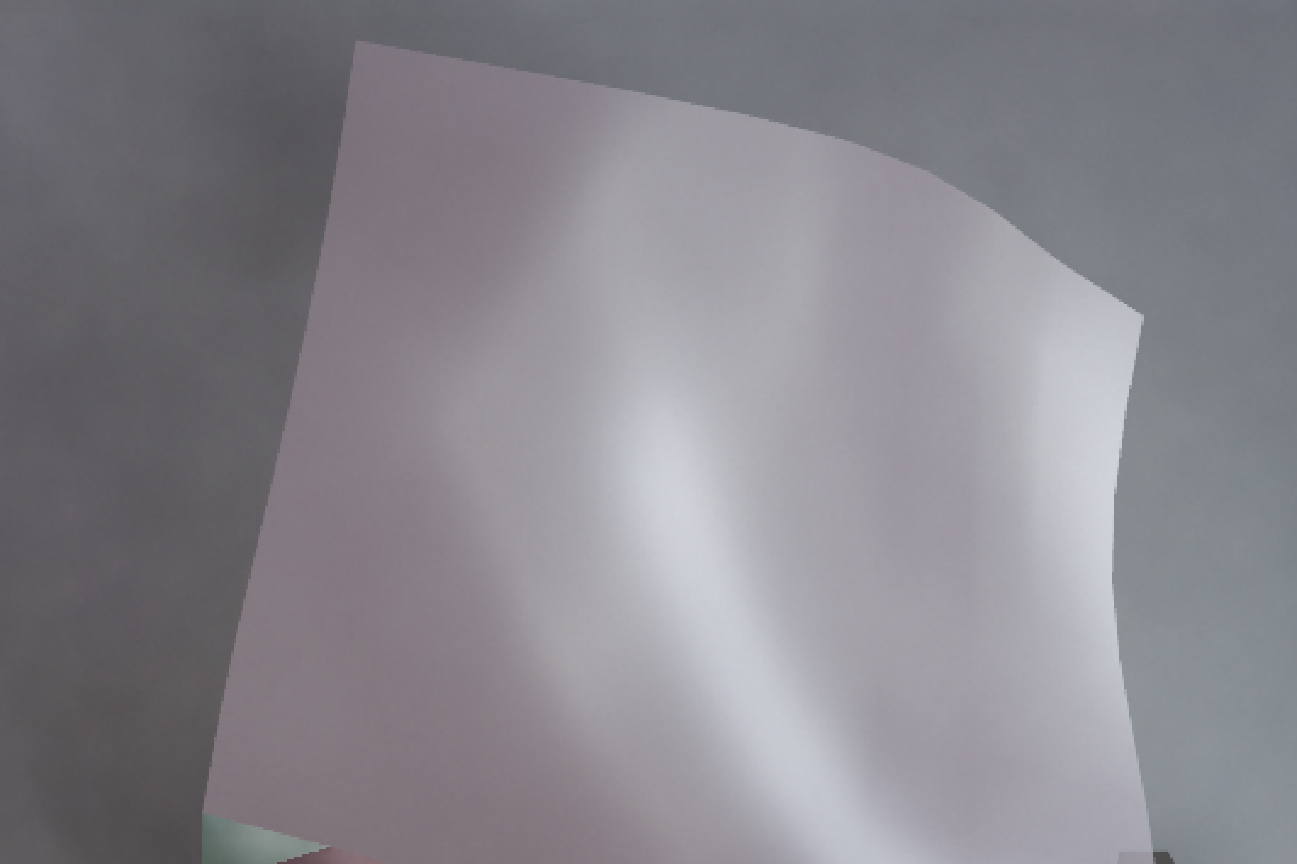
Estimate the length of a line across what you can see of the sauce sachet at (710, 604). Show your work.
True span ≈ 6.1 cm
Edge pixels: (243, 604), (1114, 604)
Apparent span = 1114 - 243 = 871 px
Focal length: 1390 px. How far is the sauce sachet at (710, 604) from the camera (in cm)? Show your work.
Distance = focal length * true span / apparent span = 1390 * 6.1 / 871 = 9.7 cm
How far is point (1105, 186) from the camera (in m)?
0.152
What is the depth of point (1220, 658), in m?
0.150
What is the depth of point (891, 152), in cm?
15.3
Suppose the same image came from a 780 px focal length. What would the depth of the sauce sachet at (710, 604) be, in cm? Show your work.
Distance = focal length * true span / apparent span = 780 * 6.1 / 871 = 5.5 cm
